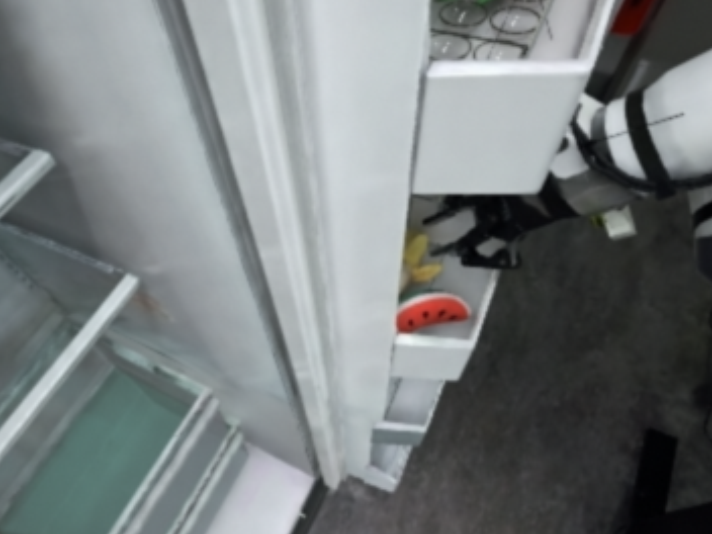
Compute the depth of the point at x=506, y=63 in camera coordinates.
=> 300 millimeters
The point at x=569, y=405 closer than 700 millimeters to the lens? True or false?
=> False
Can you tell how far the point at x=316, y=83 is from the camera?
=> 315 millimeters
Which is the more distant of the point at x=332, y=399 and the point at x=508, y=354?
=> The point at x=508, y=354
Find the distance between the point at x=332, y=399 and the point at x=688, y=100.
=> 555 millimeters
Distance from camera: which is greater, the point at x=688, y=100 or the point at x=555, y=439?
=> The point at x=555, y=439
How far are the point at x=569, y=405 and the point at x=506, y=63 from each other?
=> 1440 millimeters
I need the actual distance from the point at x=555, y=439 to the point at x=508, y=354, not the on-screen one.
=> 287 millimeters
